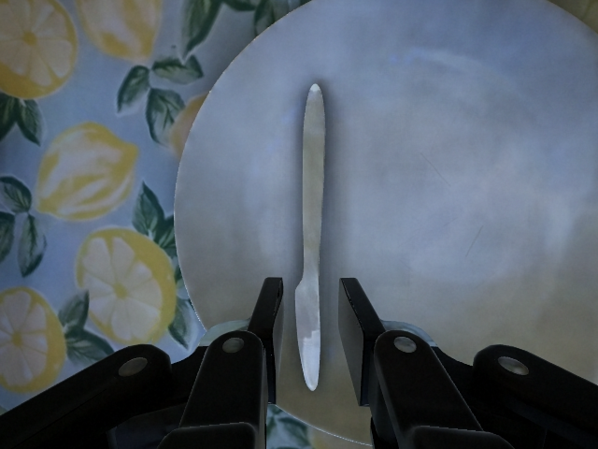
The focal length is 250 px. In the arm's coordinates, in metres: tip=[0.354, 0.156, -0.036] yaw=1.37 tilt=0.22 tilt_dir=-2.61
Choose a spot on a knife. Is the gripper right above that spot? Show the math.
Knife: at (307, 320)
Where the gripper would land: (315, 283)
Offset right in the image: about -0.004 m
Offset up in the image: about -0.019 m
Image right, in the arm's axes = (cos(yaw), sin(yaw)) = (cos(1.37), sin(1.37)) = (0.199, 0.980)
Image up, in the arm's axes = (-sin(yaw), cos(yaw)) = (-0.980, 0.199)
Move = offset right * image right + offset up * image up = -0.004 * (0.199, 0.980) + (-0.019) * (-0.980, 0.199) = (0.018, -0.008) m
New position = tip + move = (0.354, 0.156) + (0.018, -0.008) = (0.372, 0.148) m
Length of the move = sqrt(0.018^2 + (-0.008)^2) = 0.01970 m
Lined up (within 0.02 m)? 0.01970 < 0.02, so yes
